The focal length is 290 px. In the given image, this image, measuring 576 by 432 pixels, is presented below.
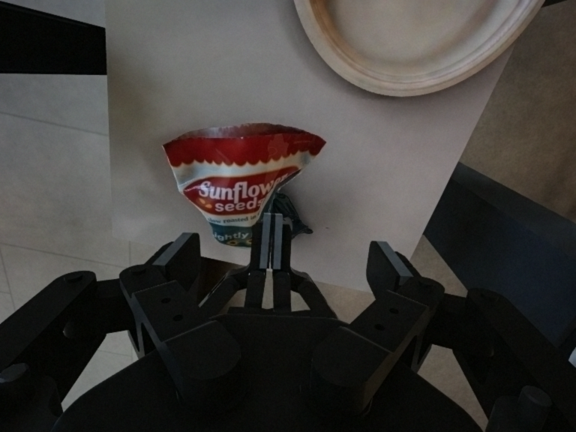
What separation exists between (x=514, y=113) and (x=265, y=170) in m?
1.115

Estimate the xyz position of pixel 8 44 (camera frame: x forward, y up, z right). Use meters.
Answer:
(0.234, 0.137, -0.224)

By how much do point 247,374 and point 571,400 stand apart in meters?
0.068

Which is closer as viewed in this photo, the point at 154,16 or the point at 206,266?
the point at 154,16

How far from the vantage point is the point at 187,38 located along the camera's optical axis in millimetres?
285

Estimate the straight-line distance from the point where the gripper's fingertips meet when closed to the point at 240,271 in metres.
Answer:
0.066

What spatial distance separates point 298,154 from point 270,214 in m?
0.094

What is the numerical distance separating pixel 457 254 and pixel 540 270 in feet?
0.552

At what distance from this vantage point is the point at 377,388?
0.061 m

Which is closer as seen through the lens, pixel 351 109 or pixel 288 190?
pixel 351 109

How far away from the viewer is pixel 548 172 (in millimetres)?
1063

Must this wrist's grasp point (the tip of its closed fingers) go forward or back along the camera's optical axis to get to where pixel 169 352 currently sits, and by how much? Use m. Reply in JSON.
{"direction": "back", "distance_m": 0.094}

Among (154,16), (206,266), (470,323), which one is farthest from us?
(206,266)

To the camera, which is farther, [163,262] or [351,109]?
[351,109]

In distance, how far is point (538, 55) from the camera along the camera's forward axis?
2.987 feet

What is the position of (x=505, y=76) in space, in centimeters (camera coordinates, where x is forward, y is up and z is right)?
(93.8, 44.9, 69.6)

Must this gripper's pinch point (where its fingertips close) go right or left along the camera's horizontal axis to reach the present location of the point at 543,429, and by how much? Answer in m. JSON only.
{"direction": "right", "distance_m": 0.056}

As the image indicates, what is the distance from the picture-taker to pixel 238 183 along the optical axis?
0.250 m

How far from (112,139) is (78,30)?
11.0 cm

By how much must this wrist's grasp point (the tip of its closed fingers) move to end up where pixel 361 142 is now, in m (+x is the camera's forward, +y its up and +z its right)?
(0.167, 0.098, 0.083)

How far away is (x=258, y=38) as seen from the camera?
0.283 meters

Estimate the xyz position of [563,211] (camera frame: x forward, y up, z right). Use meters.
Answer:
(1.124, 0.019, 1.059)

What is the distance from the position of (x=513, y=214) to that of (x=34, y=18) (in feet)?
2.034

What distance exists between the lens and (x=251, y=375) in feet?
0.211

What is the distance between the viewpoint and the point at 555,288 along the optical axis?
0.348 metres

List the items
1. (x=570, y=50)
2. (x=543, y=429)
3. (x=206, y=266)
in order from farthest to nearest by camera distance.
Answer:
(x=206, y=266), (x=570, y=50), (x=543, y=429)

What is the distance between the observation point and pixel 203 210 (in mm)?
273
